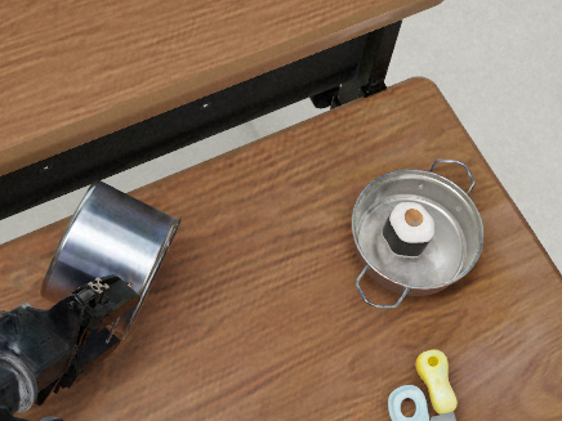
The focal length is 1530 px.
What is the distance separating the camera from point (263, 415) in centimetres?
110.6

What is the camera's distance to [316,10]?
1.122 meters

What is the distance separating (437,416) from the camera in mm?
1113

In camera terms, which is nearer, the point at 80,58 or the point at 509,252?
the point at 80,58

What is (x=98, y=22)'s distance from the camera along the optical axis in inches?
43.08

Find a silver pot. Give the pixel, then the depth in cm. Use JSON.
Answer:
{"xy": [460, 232], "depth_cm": 119.3}

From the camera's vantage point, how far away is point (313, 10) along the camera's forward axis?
112.1 cm

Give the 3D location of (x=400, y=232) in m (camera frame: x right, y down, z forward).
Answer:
(0.089, 0.016, 1.147)

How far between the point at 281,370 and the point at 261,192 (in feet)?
0.487

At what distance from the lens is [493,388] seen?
44.79 inches

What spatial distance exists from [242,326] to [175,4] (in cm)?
24.2

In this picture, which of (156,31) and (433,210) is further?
(433,210)

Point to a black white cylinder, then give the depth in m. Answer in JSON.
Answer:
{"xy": [406, 227], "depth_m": 1.147}

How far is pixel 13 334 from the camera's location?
3.163 feet

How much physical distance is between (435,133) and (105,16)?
29.6cm

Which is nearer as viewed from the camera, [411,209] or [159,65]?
[159,65]

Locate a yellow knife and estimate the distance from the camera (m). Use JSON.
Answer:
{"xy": [440, 404], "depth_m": 1.111}

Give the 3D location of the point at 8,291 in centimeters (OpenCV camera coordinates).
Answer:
(-20.1, 6.0, 112.7)

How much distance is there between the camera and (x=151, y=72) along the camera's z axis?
1080 millimetres

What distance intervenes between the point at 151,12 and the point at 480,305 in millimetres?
333
